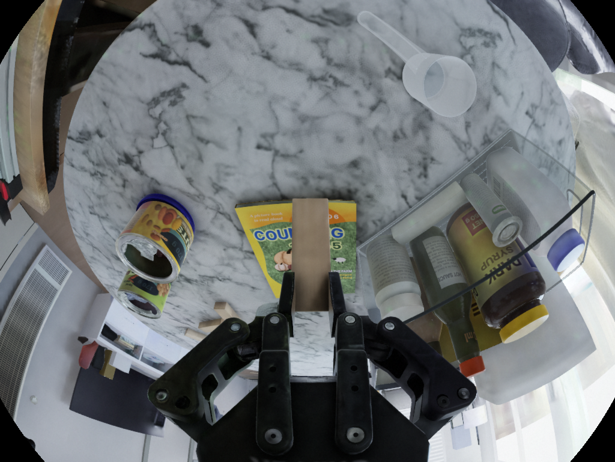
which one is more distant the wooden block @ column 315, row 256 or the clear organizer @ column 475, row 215 The clear organizer
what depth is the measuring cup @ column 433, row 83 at Around 6.5 inches
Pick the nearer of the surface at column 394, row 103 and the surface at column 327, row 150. The surface at column 394, row 103
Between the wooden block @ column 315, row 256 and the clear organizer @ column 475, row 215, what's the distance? Around 6.1 inches
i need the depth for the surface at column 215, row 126 Around 7.8 inches
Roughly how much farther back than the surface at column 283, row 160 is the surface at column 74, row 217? Around 1.8 inches
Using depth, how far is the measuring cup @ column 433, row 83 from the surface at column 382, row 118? Around 2.4 inches
